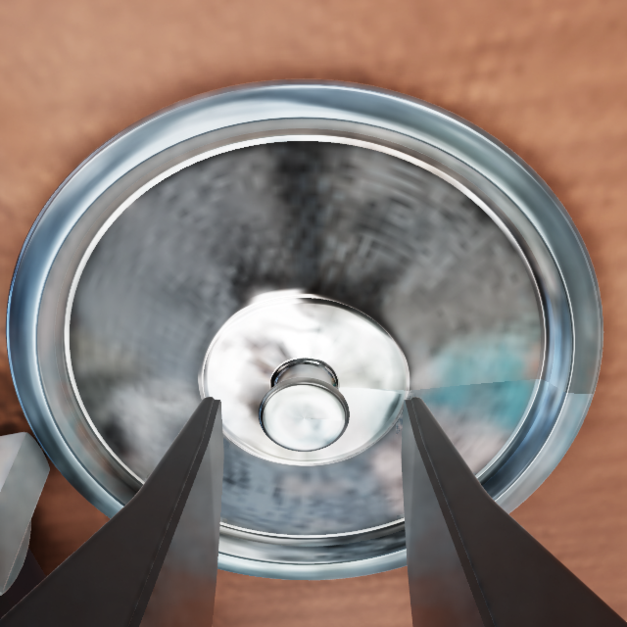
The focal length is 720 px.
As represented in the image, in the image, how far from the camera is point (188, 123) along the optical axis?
99 mm

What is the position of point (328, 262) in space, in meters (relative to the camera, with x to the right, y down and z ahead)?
(0.002, -0.008, 0.110)

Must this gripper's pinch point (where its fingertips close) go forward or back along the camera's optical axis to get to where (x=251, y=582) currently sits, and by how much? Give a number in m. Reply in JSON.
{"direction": "forward", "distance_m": 0.035}

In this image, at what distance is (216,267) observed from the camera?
11.1cm

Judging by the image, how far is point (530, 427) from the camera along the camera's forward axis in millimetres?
130

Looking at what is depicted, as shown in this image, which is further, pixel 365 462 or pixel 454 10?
pixel 365 462

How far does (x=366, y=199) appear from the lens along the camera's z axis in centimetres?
10.8

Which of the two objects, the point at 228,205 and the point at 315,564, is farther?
the point at 315,564

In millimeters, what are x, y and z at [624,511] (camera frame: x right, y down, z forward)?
(62, 40, 143)

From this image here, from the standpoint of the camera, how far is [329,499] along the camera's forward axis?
0.449 feet

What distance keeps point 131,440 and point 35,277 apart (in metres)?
0.036

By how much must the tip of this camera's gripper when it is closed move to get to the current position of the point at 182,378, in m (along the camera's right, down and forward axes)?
(-0.022, -0.008, 0.002)

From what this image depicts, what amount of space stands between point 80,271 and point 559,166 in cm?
7.6

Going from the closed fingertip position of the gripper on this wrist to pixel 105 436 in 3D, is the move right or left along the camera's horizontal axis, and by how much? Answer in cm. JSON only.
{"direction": "left", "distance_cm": 3.8}

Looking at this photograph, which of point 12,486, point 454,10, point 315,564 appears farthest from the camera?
point 315,564

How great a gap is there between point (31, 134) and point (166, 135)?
2.1 centimetres

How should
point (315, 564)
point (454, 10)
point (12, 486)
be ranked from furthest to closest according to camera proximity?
point (315, 564), point (12, 486), point (454, 10)

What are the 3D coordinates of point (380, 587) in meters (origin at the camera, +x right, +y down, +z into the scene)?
(0.014, 0.059, 0.154)

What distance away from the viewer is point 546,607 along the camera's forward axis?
0.072 m

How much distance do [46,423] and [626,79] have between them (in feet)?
0.354

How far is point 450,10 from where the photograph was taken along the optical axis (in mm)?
97

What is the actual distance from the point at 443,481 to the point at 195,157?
5.8 centimetres

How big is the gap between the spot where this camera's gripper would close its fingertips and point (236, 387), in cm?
1.5

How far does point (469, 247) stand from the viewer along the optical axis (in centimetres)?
11.2

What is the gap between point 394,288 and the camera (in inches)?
4.43
